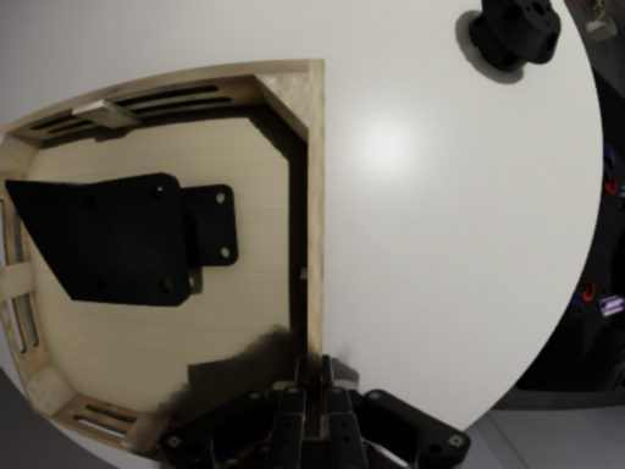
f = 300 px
nearer of pixel [431, 99] and pixel [122, 191]: Pixel [122, 191].
line length pixel [309, 218] to pixel [431, 99]: 13.3cm.
Euclidean pixel [17, 369]–pixel [122, 191]: 26.4cm.
pixel [352, 196] / pixel [486, 159] distance: 11.0cm.
pixel [352, 196] observed depth: 19.7cm.
pixel [309, 218] compared to pixel [535, 134], nearer: Pixel [309, 218].
depth to pixel [486, 159]: 19.3cm.
